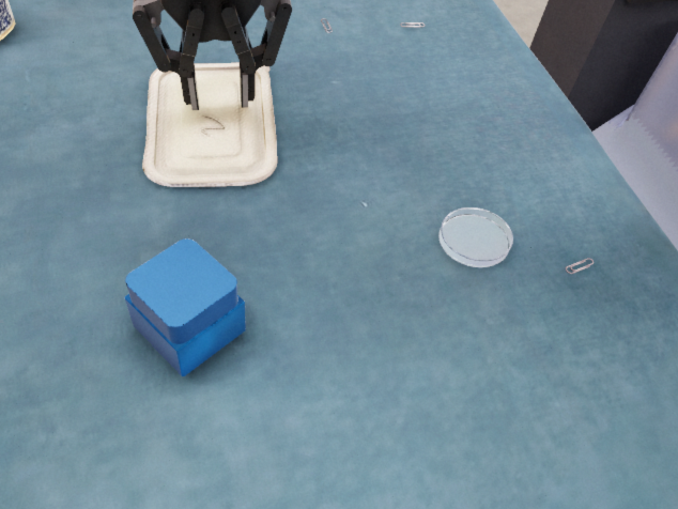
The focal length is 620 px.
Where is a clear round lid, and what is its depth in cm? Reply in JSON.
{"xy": [458, 230], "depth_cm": 53.5}
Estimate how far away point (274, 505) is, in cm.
40.5
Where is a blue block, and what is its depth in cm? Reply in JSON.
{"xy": [183, 311], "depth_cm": 41.5}
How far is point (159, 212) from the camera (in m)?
0.545
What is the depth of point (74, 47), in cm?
67.6
